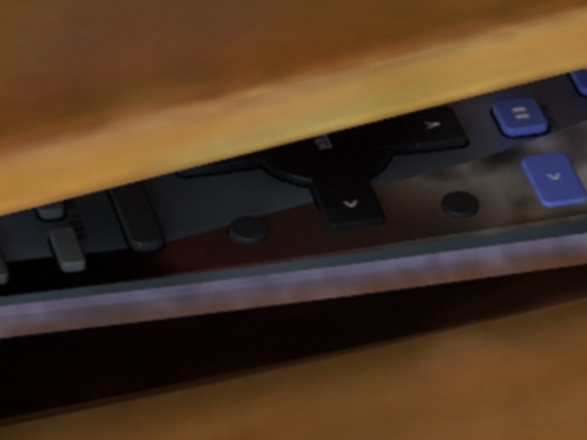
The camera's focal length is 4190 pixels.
- estimated depth of the spot at <483, 259>: 53 cm
- farther from camera (the spot at <475, 122> vs the spot at <48, 51>): The spot at <475, 122>
- the spot at <348, 218> depth from viewpoint: 53 cm
- line length the spot at <324, 10> to the spot at <475, 122>: 8 cm
